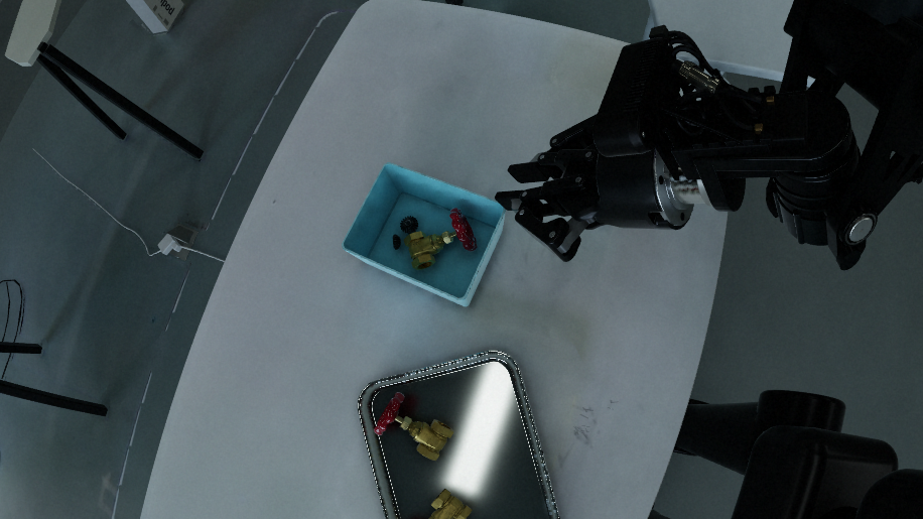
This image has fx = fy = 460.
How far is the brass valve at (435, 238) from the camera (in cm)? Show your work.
Physical span ≈ 7.3 cm
Edges: (408, 249), (471, 226)
Span in pixels = √((471 − 408)² + (249 − 226)²) = 67 px
Depth = focal length × physical span ÷ span in pixels = 460 × 7.3 ÷ 67 = 50.1 cm
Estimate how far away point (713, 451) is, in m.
0.529
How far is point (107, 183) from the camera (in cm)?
164.8
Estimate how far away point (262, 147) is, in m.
1.527
